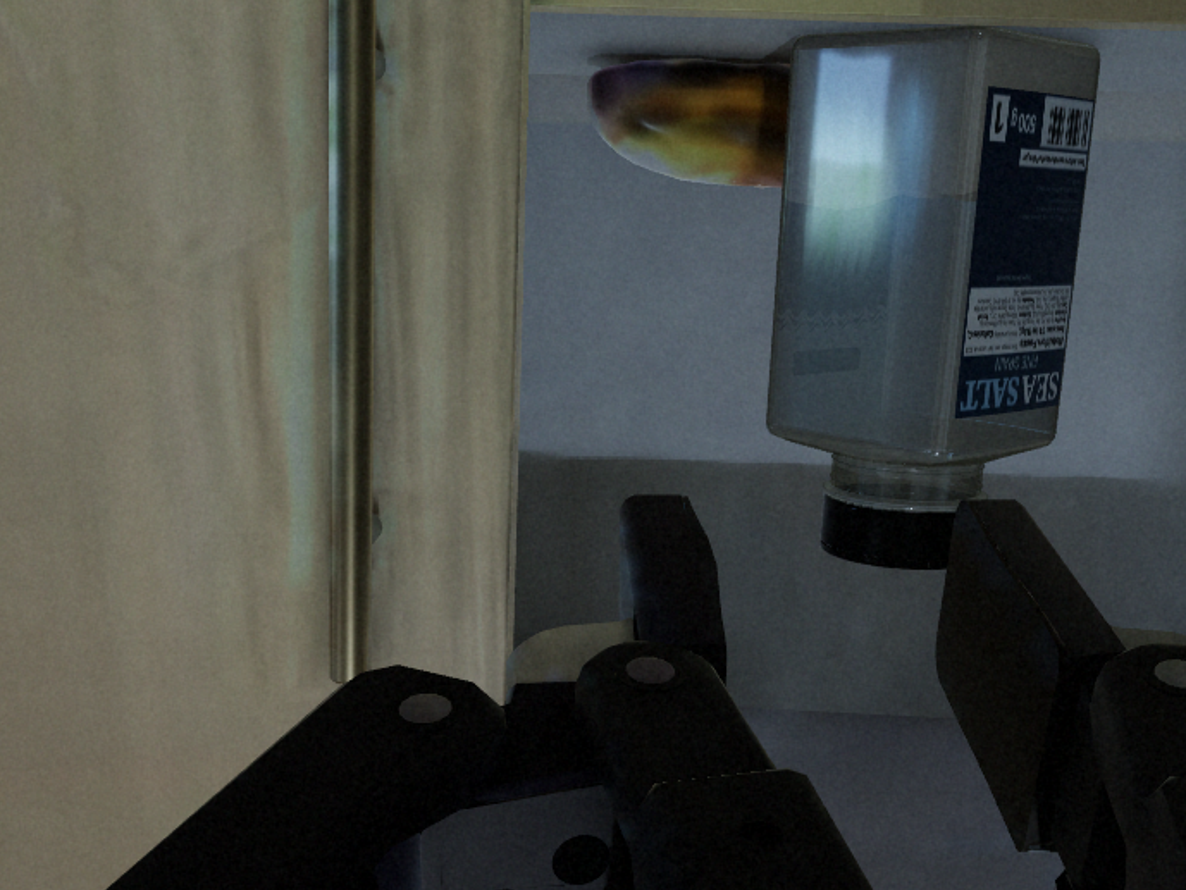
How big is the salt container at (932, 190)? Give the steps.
True span ~ 14.8 cm
Edges: (914, 510), (947, 26)
Apparent span = sqrt((947 - 914)**2 + (510 - 26)**2) = 485 px
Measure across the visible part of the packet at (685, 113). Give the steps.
True span ~ 4.5 cm
Edges: (682, 180), (689, 58)
Apparent span = sqrt((689 - 682)**2 + (180 - 58)**2) = 122 px
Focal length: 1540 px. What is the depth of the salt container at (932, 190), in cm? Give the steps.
Distance from the camera = focal length * true span / apparent span = 1540 * 14.8 / 485 = 47.0 cm
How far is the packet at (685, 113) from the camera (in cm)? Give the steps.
Distance from the camera = focal length * true span / apparent span = 1540 * 4.5 / 122 = 56.8 cm
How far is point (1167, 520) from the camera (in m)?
0.73
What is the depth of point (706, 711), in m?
0.12
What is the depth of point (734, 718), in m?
0.12
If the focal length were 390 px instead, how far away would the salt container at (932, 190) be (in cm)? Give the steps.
Distance from the camera = focal length * true span / apparent span = 390 * 14.8 / 485 = 11.9 cm
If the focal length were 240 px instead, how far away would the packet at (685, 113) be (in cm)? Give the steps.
Distance from the camera = focal length * true span / apparent span = 240 * 4.5 / 122 = 8.9 cm
